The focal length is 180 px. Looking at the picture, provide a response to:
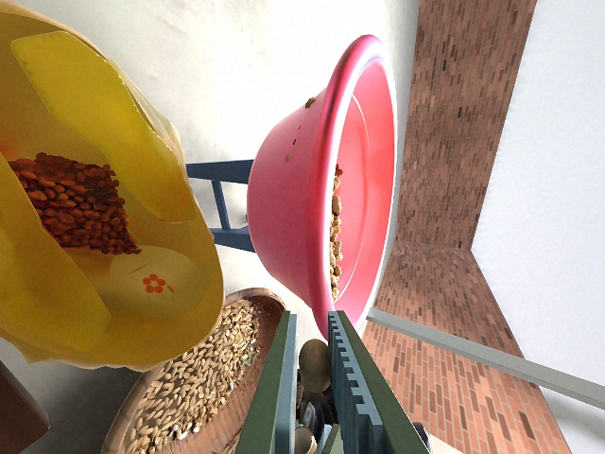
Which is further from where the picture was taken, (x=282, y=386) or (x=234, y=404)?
(x=234, y=404)

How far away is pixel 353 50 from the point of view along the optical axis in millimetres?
141

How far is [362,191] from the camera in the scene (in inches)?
17.98

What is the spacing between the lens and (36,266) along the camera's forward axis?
14.2 cm

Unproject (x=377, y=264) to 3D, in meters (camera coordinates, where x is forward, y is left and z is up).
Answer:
(0.416, -0.174, -0.086)

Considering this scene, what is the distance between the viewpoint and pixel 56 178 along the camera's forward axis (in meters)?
0.26

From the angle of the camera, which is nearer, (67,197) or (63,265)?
(63,265)

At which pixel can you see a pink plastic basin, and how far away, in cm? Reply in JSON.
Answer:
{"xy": [368, 94], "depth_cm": 28.0}

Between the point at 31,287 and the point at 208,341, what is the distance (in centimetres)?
46.8

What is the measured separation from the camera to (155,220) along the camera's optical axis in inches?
12.32

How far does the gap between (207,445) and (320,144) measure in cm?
84.4

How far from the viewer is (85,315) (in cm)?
16.5

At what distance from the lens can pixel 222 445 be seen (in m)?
0.53

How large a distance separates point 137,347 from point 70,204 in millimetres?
232

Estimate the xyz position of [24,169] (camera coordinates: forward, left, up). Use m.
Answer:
(0.230, 0.355, 0.073)

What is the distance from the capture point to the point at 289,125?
7.83 inches

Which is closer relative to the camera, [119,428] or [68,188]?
[68,188]

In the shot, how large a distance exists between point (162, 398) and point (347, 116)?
75.1cm
